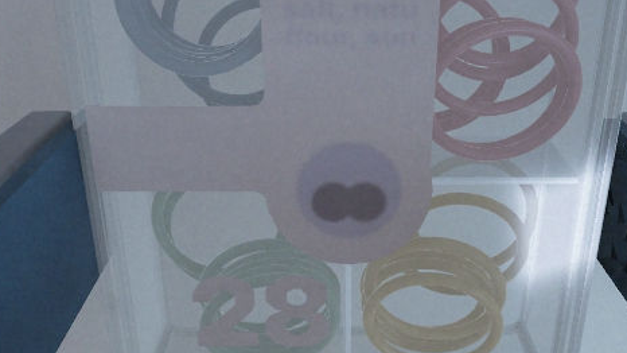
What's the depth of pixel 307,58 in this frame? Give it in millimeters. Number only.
81
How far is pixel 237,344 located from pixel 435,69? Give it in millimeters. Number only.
46
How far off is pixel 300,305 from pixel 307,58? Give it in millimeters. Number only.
33
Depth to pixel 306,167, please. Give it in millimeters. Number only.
87
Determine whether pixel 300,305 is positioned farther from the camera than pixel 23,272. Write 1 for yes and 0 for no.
1
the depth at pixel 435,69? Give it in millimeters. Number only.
81
